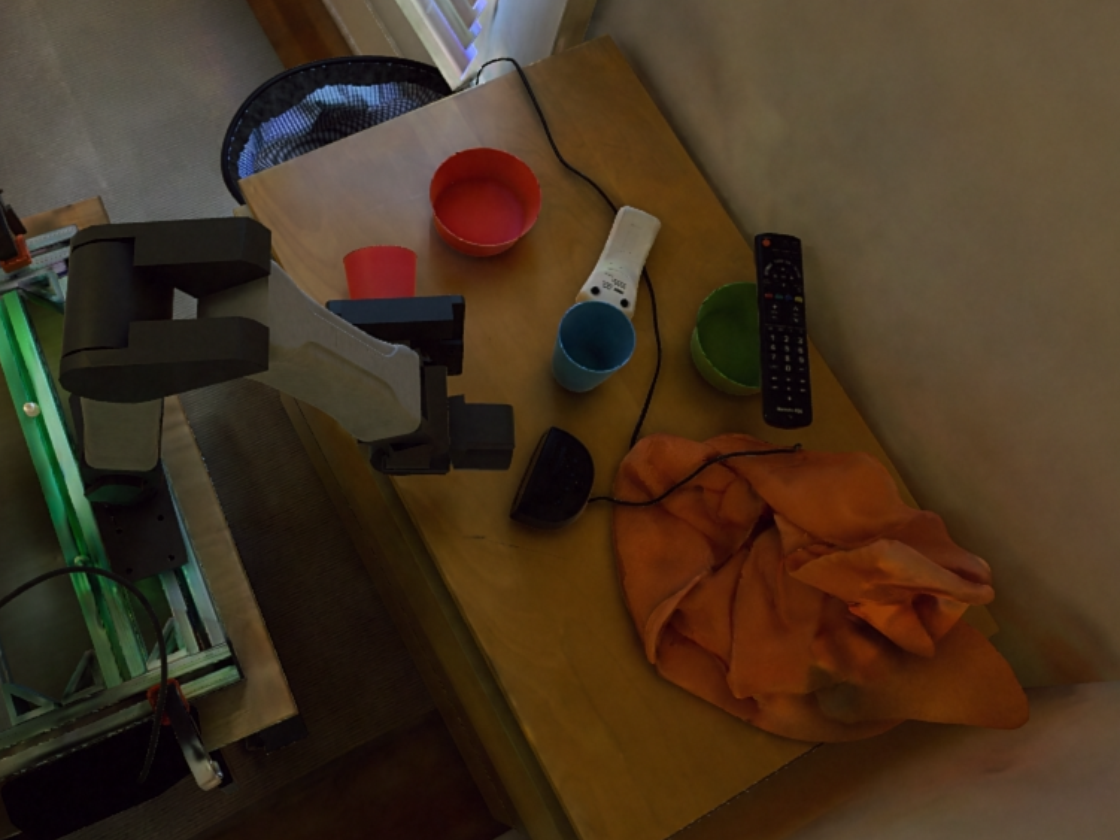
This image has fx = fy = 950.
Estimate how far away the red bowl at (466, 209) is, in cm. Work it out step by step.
Actual size: about 12.1 cm
Opposite edges: (430, 202), (540, 202)
Apparent size = 540 - 430 = 110 px
Distance = focal length * actual size / apparent size = 950 * 12.1 / 110 = 104.5 cm
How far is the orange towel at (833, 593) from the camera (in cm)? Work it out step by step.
Actual size: about 30.7 cm
Opposite edges: (627, 609), (991, 582)
Apparent size = sqrt((991 - 627)^2 + (609 - 582)^2) = 365 px
Distance = focal length * actual size / apparent size = 950 * 30.7 / 365 = 79.9 cm
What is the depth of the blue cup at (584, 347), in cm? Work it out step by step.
Actual size: about 9.8 cm
Opposite edges: (554, 378), (621, 311)
Apparent size = sqrt((621 - 554)^2 + (378 - 311)^2) = 95 px
Distance = focal length * actual size / apparent size = 950 * 9.8 / 95 = 98.0 cm
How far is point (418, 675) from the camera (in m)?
1.64
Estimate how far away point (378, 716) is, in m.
1.61
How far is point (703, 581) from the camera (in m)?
0.90
